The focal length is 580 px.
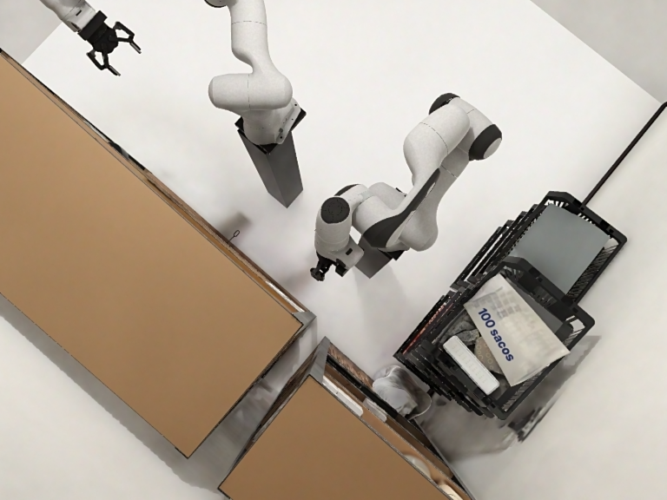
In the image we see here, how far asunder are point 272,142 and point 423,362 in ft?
3.199

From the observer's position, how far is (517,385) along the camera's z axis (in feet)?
6.088

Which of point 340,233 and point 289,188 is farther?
point 289,188

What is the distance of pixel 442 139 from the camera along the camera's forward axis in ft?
4.742

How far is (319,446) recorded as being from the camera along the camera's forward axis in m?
1.263

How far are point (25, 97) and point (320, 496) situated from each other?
3.693 feet

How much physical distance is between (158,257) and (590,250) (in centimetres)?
160.8

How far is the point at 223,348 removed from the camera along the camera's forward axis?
4.215 feet

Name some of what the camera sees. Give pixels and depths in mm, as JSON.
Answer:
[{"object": "long white plastic case", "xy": [470, 366], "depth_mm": 1765}, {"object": "white mailing bag", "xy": [497, 302], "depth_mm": 1822}, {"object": "dark crate rack", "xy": [421, 358], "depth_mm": 2148}]

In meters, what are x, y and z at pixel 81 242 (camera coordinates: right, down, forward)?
(-0.570, -0.017, 1.309)

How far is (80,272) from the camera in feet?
4.269

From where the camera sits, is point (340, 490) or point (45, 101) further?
point (45, 101)

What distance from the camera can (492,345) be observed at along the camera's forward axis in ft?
5.840

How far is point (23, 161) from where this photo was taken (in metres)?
1.328

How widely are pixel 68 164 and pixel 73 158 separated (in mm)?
18

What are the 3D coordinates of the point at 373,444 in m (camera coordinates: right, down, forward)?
(0.088, 0.424, 1.264)

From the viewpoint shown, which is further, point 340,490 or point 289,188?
point 289,188

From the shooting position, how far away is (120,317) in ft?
4.234
